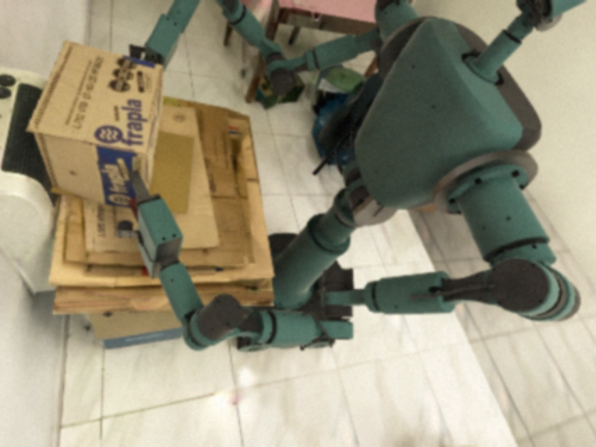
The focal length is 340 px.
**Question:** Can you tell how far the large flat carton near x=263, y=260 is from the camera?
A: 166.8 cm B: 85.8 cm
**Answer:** B

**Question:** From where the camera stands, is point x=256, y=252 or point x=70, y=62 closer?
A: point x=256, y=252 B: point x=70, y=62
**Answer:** B

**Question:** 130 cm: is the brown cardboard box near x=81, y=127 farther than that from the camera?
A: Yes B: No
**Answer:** B

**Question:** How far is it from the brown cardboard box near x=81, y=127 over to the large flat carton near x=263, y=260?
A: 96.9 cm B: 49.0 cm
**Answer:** B

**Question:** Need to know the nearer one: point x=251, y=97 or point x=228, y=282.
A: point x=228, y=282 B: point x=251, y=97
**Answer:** A

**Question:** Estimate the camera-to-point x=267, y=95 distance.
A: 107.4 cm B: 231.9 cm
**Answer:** B

